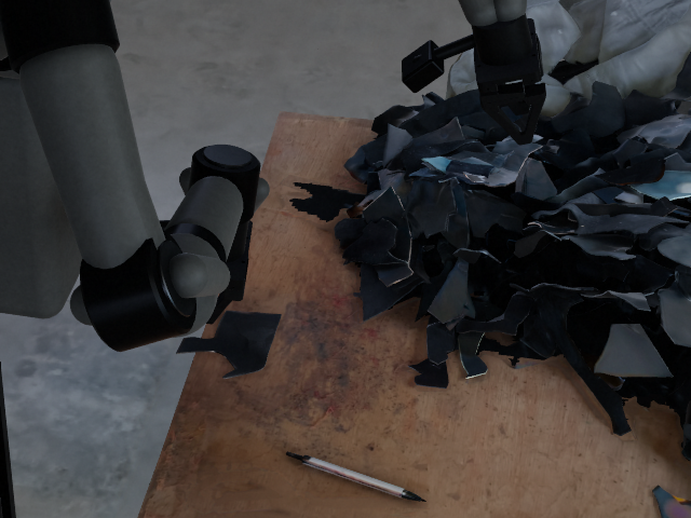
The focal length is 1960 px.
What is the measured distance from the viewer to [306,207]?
226.4 centimetres

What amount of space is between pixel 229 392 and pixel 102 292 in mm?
496

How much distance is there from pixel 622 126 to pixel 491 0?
1.499 feet

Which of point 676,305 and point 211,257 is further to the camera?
point 676,305

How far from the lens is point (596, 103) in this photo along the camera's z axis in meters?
2.37

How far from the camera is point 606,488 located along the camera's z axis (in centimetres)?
191.1

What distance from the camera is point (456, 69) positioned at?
2.48 m

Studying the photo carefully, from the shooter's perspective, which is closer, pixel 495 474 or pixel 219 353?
pixel 495 474

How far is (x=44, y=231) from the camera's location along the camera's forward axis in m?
1.83

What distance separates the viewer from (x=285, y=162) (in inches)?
91.99

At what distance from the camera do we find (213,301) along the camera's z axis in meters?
1.62

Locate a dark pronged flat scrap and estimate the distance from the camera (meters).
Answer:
[236,328], 2.084 meters

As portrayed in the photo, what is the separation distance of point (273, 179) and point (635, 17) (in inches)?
21.19

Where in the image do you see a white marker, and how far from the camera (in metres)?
(358, 477), 1.900 metres

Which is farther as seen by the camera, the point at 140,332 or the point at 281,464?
the point at 281,464

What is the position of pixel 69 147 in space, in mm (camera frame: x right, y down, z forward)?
(-214, -87, 1520)

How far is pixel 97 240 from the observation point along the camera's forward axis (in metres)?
1.53

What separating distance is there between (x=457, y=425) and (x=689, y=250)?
0.977ft

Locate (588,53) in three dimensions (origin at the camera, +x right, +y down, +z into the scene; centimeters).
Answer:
(31.6, -26.7, 255.0)
